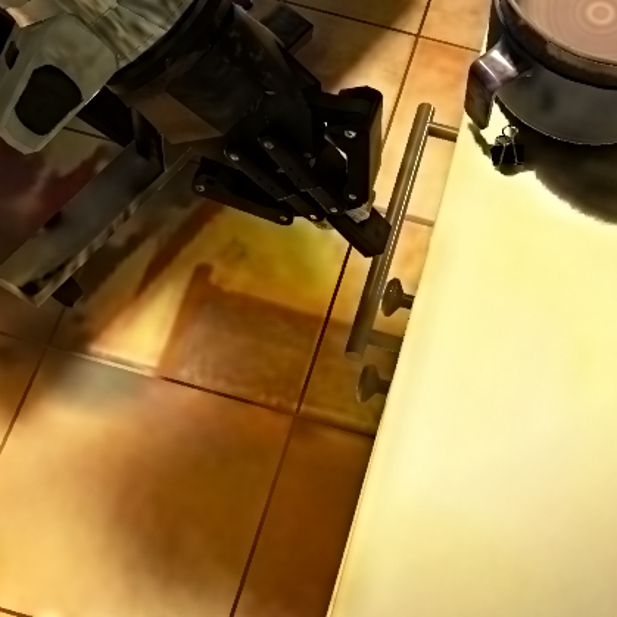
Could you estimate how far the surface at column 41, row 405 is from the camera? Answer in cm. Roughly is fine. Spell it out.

One hundred forty-seven centimetres

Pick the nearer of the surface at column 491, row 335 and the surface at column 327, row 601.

The surface at column 491, row 335

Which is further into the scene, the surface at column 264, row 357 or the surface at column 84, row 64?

The surface at column 264, row 357

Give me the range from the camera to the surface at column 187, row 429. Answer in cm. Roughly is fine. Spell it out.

One hundred forty-six centimetres

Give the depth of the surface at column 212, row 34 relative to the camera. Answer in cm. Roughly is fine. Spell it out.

Fifty centimetres

